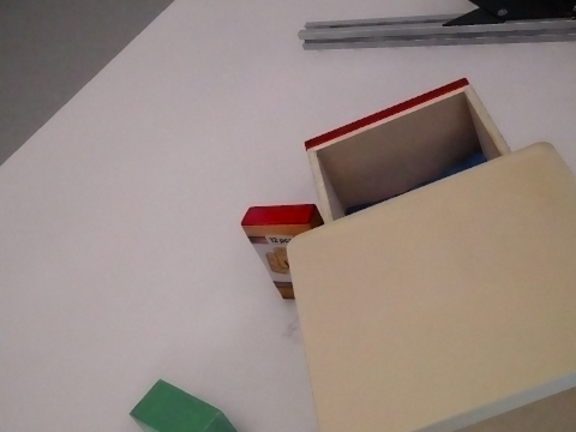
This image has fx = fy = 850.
How far from the camera would you say the surface at x=389, y=119 is?
Options: 861 millimeters | 547 millimeters
547 millimeters
Identify the one closer to the camera: the surface at x=358, y=90 or the surface at x=249, y=292.
Options: the surface at x=249, y=292 | the surface at x=358, y=90
the surface at x=249, y=292
If I'm looking through this camera, how far away is the drawer at x=395, y=136?
Options: 553 millimeters | 2070 millimeters | 1070 millimeters | 4003 millimeters
553 millimeters
The surface at x=331, y=373 and the surface at x=303, y=256: which one is nearer to the camera?
Options: the surface at x=303, y=256 | the surface at x=331, y=373
the surface at x=331, y=373
The surface at x=562, y=227 is how far from the camera?
Options: 246 millimeters | 399 millimeters
399 millimeters
Tell me how far into the scene the surface at x=195, y=23 sits, measured from the camera.
Options: 1006 millimeters | 1938 millimeters | 271 millimeters | 522 millimeters
1006 millimeters
What distance is there between the drawer at x=395, y=136 and the surface at x=249, y=292?
Options: 157 millimeters | 80 millimeters
157 millimeters
The surface at x=303, y=256 from the surface at x=331, y=373, distance?
Options: 42 millimeters | 10 millimeters | 85 millimeters | 21 millimeters
85 millimeters
